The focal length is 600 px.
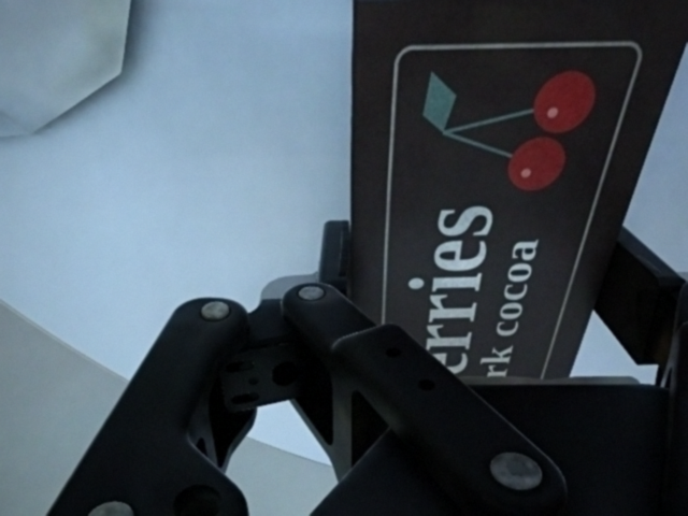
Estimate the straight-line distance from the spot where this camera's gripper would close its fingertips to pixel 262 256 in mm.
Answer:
88

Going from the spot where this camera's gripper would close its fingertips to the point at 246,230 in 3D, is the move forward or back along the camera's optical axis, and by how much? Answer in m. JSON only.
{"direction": "forward", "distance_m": 0.052}

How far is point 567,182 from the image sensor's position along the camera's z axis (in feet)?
0.43

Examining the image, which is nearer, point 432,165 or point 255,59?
point 432,165

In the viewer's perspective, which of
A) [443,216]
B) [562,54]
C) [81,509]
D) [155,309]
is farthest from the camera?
[155,309]

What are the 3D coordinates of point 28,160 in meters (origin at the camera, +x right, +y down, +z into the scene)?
(-0.106, -0.033, 0.202)

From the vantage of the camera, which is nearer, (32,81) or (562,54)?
(562,54)

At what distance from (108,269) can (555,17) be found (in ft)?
0.61

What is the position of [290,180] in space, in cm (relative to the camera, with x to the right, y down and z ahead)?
(-1.8, -2.7, 20.8)

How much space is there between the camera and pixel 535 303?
0.15 m

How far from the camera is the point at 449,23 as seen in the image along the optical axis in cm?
10.8

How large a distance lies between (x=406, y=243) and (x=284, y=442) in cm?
20.4

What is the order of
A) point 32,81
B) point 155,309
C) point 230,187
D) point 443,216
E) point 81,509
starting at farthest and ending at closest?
1. point 155,309
2. point 230,187
3. point 32,81
4. point 443,216
5. point 81,509

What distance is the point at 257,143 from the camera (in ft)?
0.65

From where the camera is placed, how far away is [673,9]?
108mm

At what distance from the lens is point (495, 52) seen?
112 millimetres

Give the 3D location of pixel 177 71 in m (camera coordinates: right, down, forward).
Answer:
(-0.050, -0.056, 0.182)

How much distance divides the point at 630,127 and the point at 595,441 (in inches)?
2.68

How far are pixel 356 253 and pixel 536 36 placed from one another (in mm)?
61

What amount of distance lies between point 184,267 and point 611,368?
0.20m

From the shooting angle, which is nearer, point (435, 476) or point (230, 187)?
point (435, 476)

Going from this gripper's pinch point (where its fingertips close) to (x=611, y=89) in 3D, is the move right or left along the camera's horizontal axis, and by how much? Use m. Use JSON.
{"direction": "right", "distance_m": 0.018}

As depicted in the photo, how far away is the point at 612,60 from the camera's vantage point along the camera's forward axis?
11.4cm

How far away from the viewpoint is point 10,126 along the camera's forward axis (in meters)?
0.19

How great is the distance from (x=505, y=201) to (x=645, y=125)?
3.1 cm

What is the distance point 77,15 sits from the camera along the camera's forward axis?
15.9cm

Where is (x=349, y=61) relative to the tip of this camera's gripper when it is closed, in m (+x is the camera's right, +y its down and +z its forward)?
(-0.032, -0.054, 0.011)
